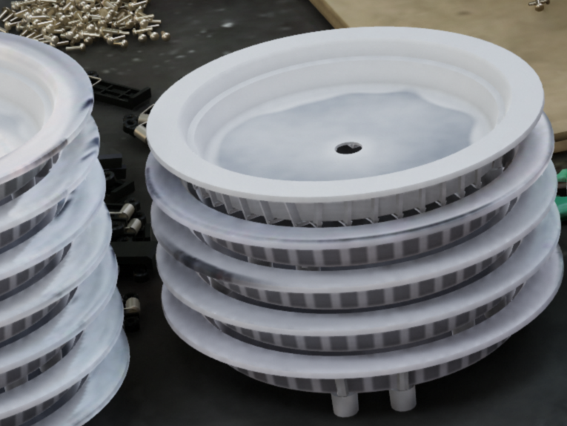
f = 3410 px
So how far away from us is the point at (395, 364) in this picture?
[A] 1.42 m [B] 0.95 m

[A] 1.42 m

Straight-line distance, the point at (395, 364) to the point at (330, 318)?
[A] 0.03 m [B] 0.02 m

[A] 0.03 m

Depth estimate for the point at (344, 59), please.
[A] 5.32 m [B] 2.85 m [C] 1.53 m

[C] 1.53 m

